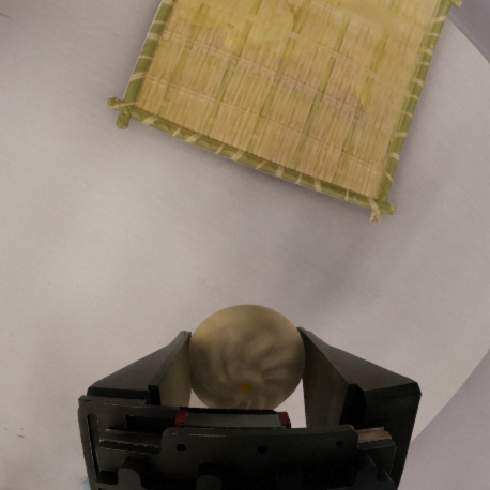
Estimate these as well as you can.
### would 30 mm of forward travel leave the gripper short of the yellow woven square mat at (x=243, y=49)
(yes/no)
yes

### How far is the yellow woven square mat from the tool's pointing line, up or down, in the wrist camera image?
204 mm up

